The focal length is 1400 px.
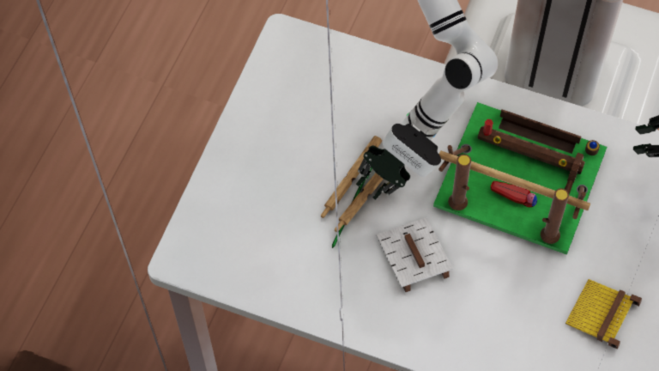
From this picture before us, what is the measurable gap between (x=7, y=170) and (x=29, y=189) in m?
0.079

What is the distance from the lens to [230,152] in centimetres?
256.2

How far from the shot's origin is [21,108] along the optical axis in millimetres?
3480

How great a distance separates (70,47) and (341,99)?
1184 millimetres

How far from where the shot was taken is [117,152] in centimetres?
341.7

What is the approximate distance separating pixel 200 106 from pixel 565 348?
139.8 centimetres

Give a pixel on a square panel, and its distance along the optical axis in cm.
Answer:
(410,241), 244.7 cm

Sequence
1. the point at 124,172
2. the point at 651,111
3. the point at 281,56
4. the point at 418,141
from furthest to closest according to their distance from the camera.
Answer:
the point at 124,172 > the point at 651,111 > the point at 281,56 > the point at 418,141

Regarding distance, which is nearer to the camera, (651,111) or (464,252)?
(464,252)

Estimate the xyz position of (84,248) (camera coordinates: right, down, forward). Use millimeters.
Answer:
(-576, 148, 3296)

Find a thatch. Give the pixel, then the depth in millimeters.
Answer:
(595, 316), 2389 millimeters

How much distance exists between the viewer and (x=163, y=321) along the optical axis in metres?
3.206

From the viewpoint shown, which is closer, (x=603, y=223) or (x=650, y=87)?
(x=603, y=223)

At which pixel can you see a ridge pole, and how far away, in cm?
(530, 187), 237.6 cm

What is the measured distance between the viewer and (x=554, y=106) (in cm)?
260.0

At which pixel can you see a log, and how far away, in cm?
(527, 148), 251.5 cm

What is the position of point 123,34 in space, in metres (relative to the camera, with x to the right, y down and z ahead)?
(-0.527, -0.385, 3.580)

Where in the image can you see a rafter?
(347, 214)

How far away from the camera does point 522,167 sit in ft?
8.279

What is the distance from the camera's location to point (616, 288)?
2424 mm

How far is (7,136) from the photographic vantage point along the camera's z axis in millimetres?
3443

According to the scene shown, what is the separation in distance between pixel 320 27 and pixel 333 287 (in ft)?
1.782
